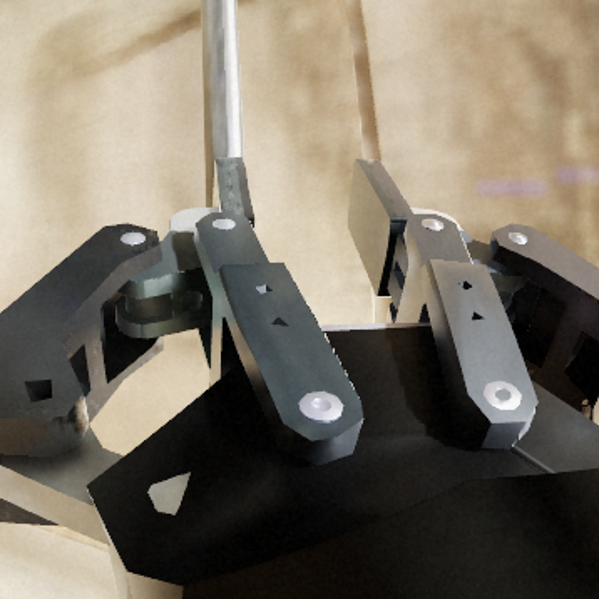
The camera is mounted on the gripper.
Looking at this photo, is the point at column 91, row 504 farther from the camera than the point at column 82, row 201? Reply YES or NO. NO.
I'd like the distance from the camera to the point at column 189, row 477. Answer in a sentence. Relative to the camera, the point at column 189, row 477 sits at a depth of 3.0 inches.
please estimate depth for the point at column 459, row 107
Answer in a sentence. From where the picture was taken, the point at column 459, row 107 is about 7.0 inches away.
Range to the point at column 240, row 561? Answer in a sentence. The point at column 240, row 561 has a depth from the camera of 2.6 inches.
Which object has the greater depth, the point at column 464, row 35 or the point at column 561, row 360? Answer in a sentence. Between the point at column 464, row 35 and the point at column 561, row 360, the greater distance from the camera belongs to the point at column 464, row 35.
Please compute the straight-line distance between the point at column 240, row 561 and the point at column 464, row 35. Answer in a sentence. The distance separating the point at column 240, row 561 and the point at column 464, row 35 is roughly 6.5 inches.
